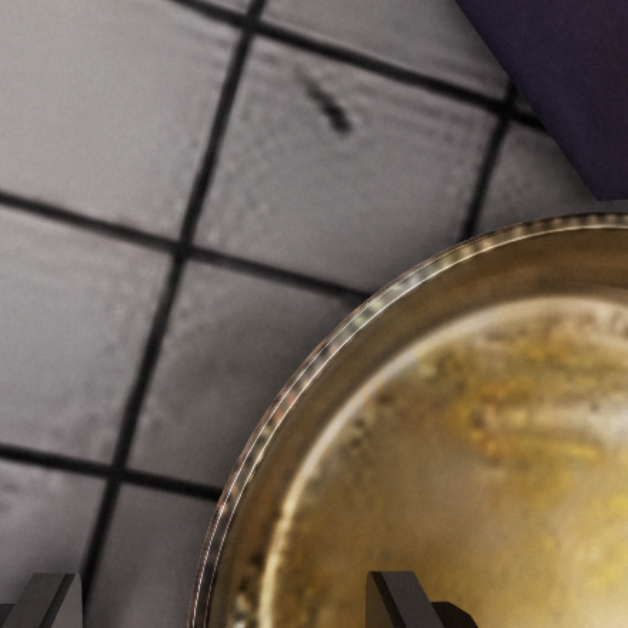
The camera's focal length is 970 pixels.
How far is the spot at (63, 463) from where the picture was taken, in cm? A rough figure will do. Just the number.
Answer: 15
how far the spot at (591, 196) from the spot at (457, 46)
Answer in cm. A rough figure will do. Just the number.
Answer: 4
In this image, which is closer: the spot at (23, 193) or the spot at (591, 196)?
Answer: spot at (23, 193)
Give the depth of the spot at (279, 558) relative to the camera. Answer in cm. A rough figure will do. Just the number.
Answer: 17
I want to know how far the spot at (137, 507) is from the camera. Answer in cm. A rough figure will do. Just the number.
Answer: 16
